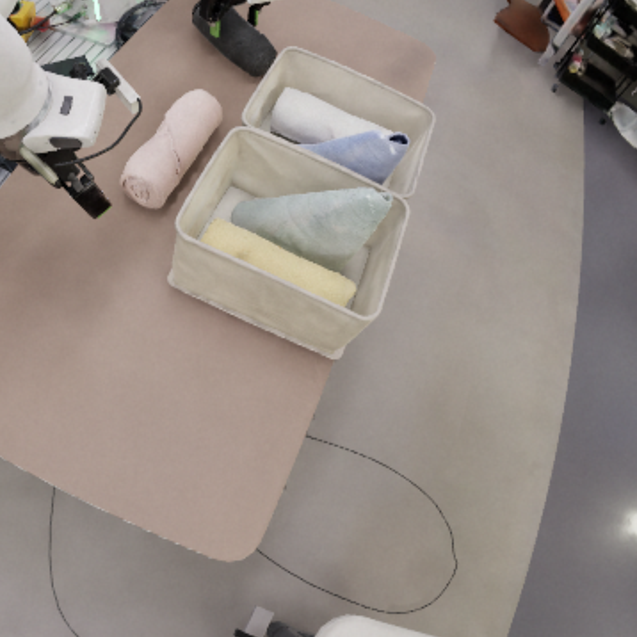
the pink rolled towel at pixel (x=141, y=182) physical width = 73 mm
